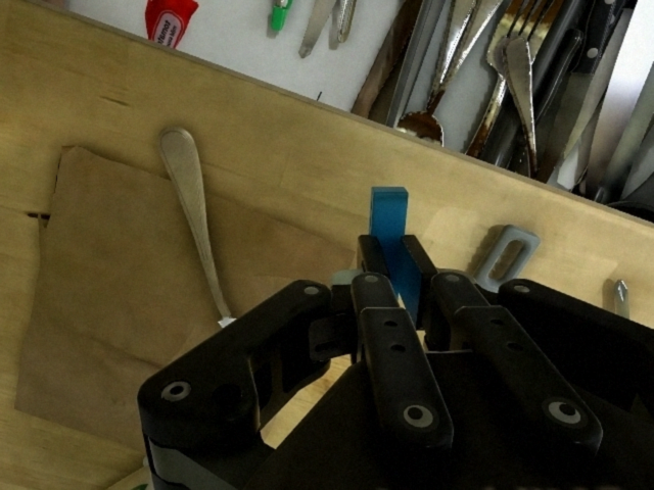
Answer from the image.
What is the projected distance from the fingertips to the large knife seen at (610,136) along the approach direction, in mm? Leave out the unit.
217
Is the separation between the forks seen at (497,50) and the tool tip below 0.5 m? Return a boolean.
true
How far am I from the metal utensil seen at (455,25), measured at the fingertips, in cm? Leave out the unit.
27.1
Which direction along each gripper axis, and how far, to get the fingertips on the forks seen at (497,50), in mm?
right: 129, up: 83, forward: 228
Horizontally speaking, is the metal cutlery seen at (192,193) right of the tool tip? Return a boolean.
false
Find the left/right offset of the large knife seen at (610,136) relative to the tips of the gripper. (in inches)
right: 9.4
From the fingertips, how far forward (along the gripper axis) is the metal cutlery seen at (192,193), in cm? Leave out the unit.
6.3
